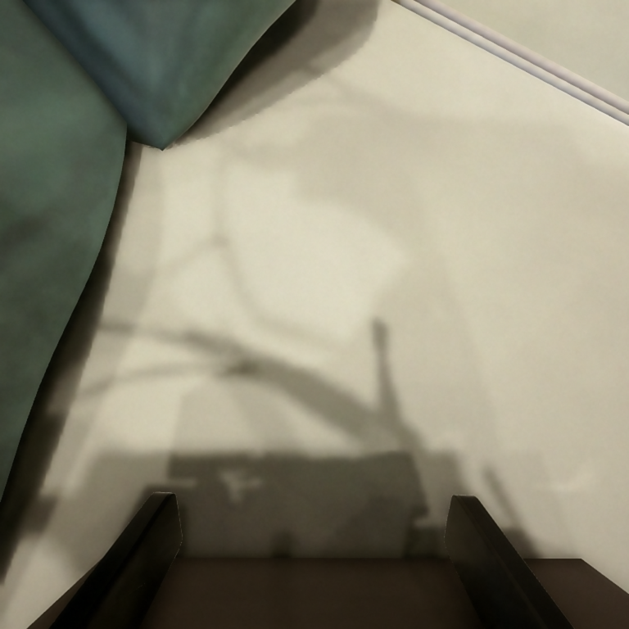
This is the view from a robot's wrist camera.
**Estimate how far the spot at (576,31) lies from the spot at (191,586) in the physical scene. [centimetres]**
About 35.8 cm

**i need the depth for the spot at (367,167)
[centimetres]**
About 9.5 cm

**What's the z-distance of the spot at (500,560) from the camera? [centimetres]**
About 4.4 cm

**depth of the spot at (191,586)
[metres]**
About 0.059 m

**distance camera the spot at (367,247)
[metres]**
About 0.087 m

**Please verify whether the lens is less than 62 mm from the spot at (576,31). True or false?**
False

